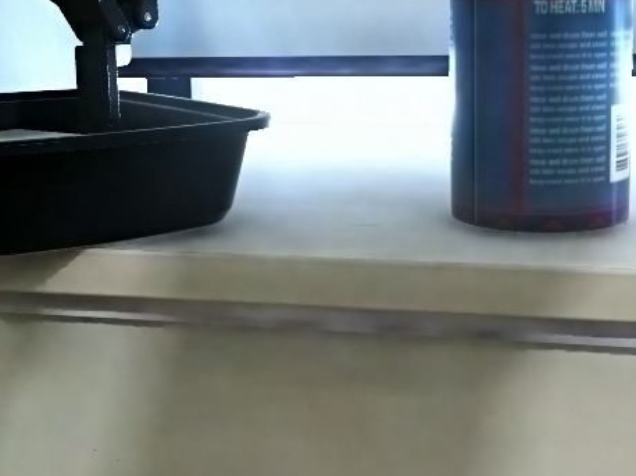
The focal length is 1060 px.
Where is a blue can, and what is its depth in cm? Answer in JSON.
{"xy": [542, 146], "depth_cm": 40.3}
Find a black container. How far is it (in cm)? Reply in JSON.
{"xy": [86, 186], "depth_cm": 39.0}
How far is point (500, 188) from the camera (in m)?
0.411
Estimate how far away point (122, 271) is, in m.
0.400
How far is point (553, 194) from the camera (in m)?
0.405
